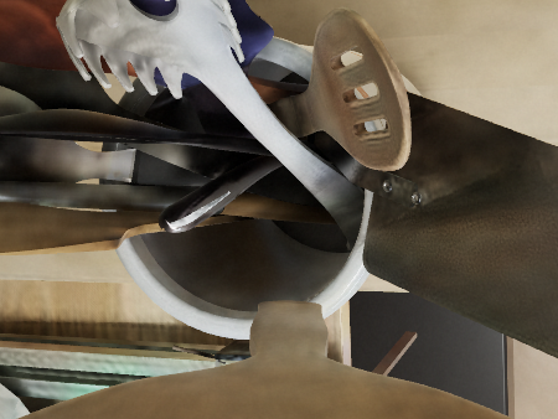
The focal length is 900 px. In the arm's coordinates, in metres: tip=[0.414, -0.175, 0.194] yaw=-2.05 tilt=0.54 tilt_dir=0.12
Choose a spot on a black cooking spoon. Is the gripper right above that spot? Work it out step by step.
Black cooking spoon: pixel (67, 122)
Spot straight below the gripper: (505, 167)
Gap right in the picture ≈ -0.163 m
Gap up in the picture ≈ 0.016 m
Picture right, in the arm's axes = (cos(yaw), sin(yaw)) = (cos(-2.05), sin(-2.05)) = (-0.461, -0.887)
Picture up, in the arm's axes = (-sin(yaw), cos(yaw)) = (0.887, -0.461)
Move = gap right × picture right + gap up × picture up = -0.163 × (-0.461, -0.887) + 0.016 × (0.887, -0.461) = (0.089, 0.137) m
Goal = tip + move = (0.414, -0.175) + (0.089, 0.137) = (0.503, -0.038) m
Distance to move = √(0.089² + 0.137²) = 0.163 m
Lined up (within 0.02 m)? 0.163 ≥ 0.02, so no
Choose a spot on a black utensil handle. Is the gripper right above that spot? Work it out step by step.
Black utensil handle: pixel (218, 190)
Spot straight below the gripper: (505, 167)
Gap right in the picture ≈ -0.140 m
Gap up in the picture ≈ -0.022 m
Picture right, in the arm's axes = (cos(yaw), sin(yaw)) = (cos(-2.05), sin(-2.05)) = (-0.461, -0.887)
Picture up, in the arm's axes = (-sin(yaw), cos(yaw)) = (0.887, -0.461)
Move = gap right × picture right + gap up × picture up = -0.140 × (-0.461, -0.887) + (-0.022) × (0.887, -0.461) = (0.045, 0.134) m
Goal = tip + move = (0.414, -0.175) + (0.045, 0.134) = (0.459, -0.041) m
Distance to move = √(0.045² + 0.134²) = 0.141 m
Lined up (within 0.02 m)? 0.141 ≥ 0.02, so no
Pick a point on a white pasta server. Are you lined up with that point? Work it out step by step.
White pasta server: pixel (208, 13)
Spot straight below the gripper: (505, 167)
Gap right in the picture ≈ -0.107 m
Gap up in the picture ≈ 0.057 m
Picture right, in the arm's axes = (cos(yaw), sin(yaw)) = (cos(-2.05), sin(-2.05)) = (-0.461, -0.887)
Picture up, in the arm's axes = (-sin(yaw), cos(yaw)) = (0.887, -0.461)
Move = gap right × picture right + gap up × picture up = -0.107 × (-0.461, -0.887) + 0.057 × (0.887, -0.461) = (0.100, 0.069) m
Goal = tip + move = (0.414, -0.175) + (0.100, 0.069) = (0.514, -0.106) m
Distance to move = √(0.100² + 0.069²) = 0.121 m
Lined up (within 0.02 m)? 0.121 ≥ 0.02, so no
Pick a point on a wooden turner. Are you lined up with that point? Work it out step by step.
Wooden turner: pixel (22, 223)
Spot straight below the gripper: (505, 167)
Gap right in the picture ≈ -0.174 m
Gap up in the picture ≈ -0.023 m
Picture right, in the arm's axes = (cos(yaw), sin(yaw)) = (cos(-2.05), sin(-2.05)) = (-0.461, -0.887)
Picture up, in the arm's axes = (-sin(yaw), cos(yaw)) = (0.887, -0.461)
Move = gap right × picture right + gap up × picture up = -0.174 × (-0.461, -0.887) + (-0.023) × (0.887, -0.461) = (0.060, 0.165) m
Goal = tip + move = (0.414, -0.175) + (0.060, 0.165) = (0.474, -0.010) m
Distance to move = √(0.060² + 0.165²) = 0.176 m
Lined up (within 0.02 m)? 0.176 ≥ 0.02, so no
